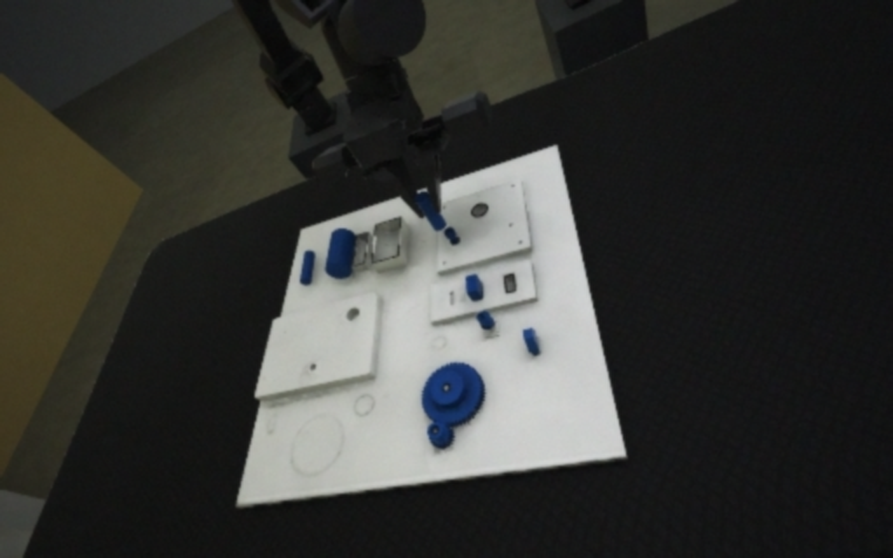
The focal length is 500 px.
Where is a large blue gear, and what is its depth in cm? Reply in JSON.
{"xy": [466, 400], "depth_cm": 45.5}
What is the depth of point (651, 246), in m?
0.489
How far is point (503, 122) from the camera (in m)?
0.698
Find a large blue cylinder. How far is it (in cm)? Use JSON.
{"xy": [340, 269], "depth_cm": 62.0}
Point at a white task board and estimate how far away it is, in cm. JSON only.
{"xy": [374, 323], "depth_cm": 55.1}
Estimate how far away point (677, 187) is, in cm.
51.7
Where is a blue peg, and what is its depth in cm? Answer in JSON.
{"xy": [422, 203], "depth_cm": 52.1}
